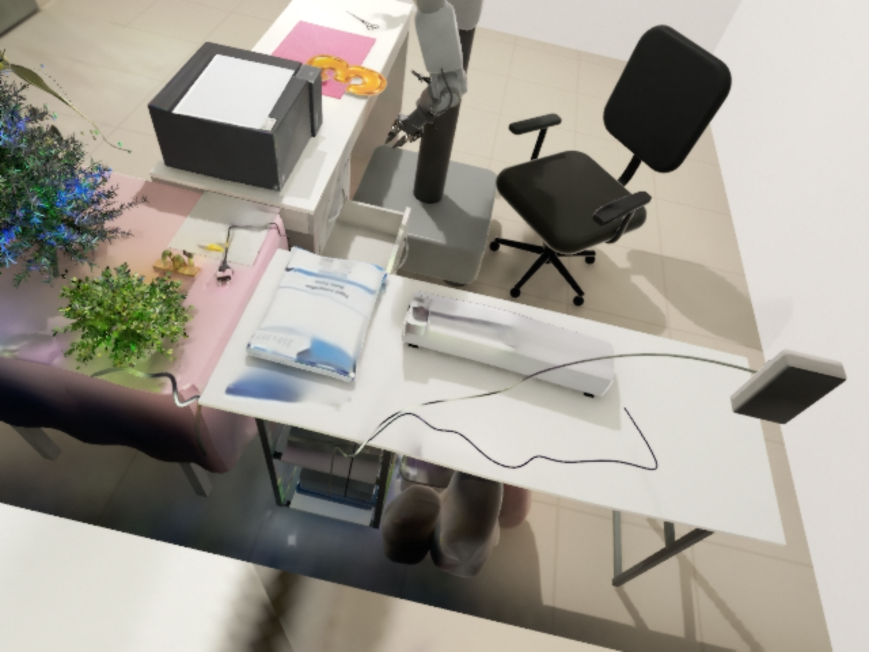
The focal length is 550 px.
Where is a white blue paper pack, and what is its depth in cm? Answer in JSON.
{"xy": [321, 317], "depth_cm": 125.9}
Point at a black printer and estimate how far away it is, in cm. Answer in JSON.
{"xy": [213, 143], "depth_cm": 139.4}
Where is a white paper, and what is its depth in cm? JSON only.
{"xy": [235, 99], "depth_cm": 141.3}
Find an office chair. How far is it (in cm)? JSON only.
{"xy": [568, 185], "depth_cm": 220.0}
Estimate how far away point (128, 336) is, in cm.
108.8
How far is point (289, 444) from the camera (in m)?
1.450
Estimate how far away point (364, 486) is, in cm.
159.3
